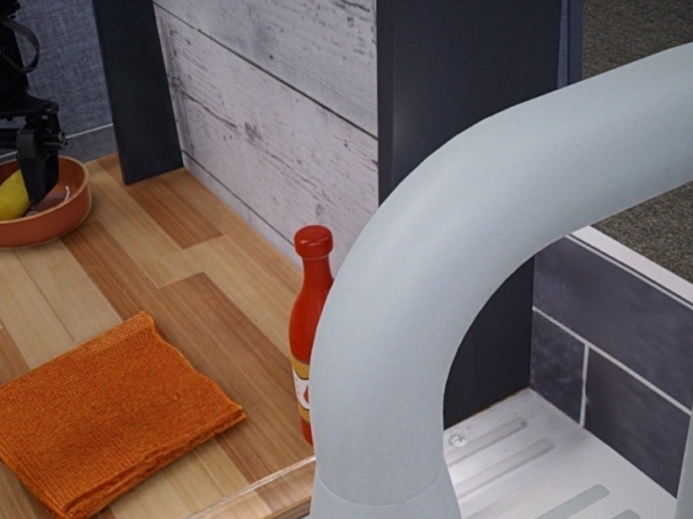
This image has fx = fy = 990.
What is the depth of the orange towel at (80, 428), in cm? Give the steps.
Real size ≈ 10.3 cm
Edges: (12, 473), (187, 359)
Size in the image = √((187 - 12)² + (473 - 359)²) = 209 px
Depth = focal length · real size / size in the image = 990 · 10.3 / 209 = 48.8 cm
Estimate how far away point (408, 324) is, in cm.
16.8
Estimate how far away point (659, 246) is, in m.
1.509
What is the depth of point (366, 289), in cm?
17.0
